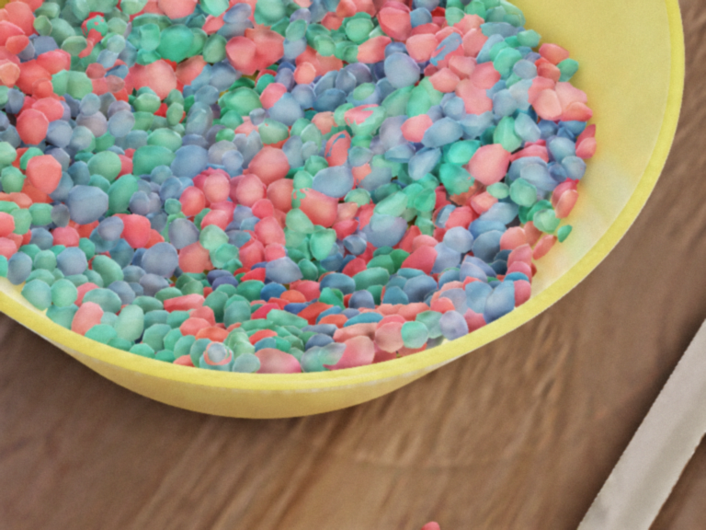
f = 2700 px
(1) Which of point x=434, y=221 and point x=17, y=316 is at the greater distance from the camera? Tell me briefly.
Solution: Comparing point x=434, y=221 with point x=17, y=316, the object at greater depth is point x=434, y=221.
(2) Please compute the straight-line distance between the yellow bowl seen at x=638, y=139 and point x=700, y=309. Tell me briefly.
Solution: The direct distance between the yellow bowl seen at x=638, y=139 and point x=700, y=309 works out to 6.3cm.
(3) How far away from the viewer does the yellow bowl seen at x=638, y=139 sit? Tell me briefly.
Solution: The camera sees the yellow bowl seen at x=638, y=139 at a depth of 56.5cm.
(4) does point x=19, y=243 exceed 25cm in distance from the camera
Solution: Yes
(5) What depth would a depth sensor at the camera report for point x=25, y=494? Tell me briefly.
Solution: Along the camera's viewing axis, point x=25, y=494 is 57.8cm out.
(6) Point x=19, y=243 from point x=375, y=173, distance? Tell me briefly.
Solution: The actual distance between point x=19, y=243 and point x=375, y=173 is close to 8.5cm.
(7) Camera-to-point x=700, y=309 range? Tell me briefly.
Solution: Relative to the camera, point x=700, y=309 sits at a depth of 61.3cm.
